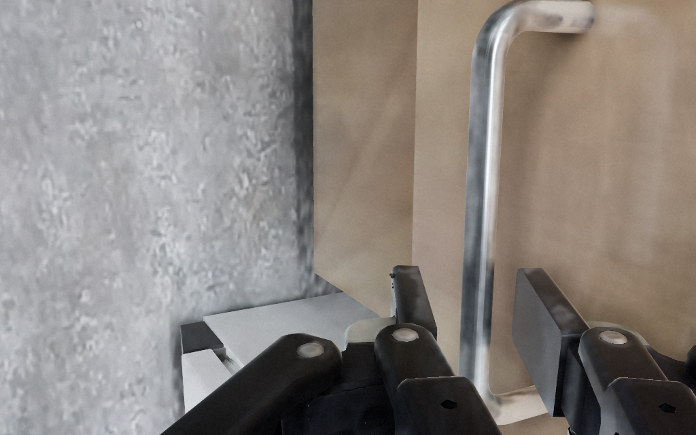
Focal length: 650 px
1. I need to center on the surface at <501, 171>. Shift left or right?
right
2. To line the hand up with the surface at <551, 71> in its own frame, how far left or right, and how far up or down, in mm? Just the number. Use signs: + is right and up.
[23, 58]
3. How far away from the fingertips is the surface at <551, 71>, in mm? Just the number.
65
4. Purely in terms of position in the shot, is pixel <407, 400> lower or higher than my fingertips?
lower
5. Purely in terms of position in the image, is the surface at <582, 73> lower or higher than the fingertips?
higher
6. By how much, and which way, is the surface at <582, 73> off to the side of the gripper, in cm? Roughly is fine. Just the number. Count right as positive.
3
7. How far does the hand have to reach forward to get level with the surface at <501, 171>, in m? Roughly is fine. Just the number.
0.03
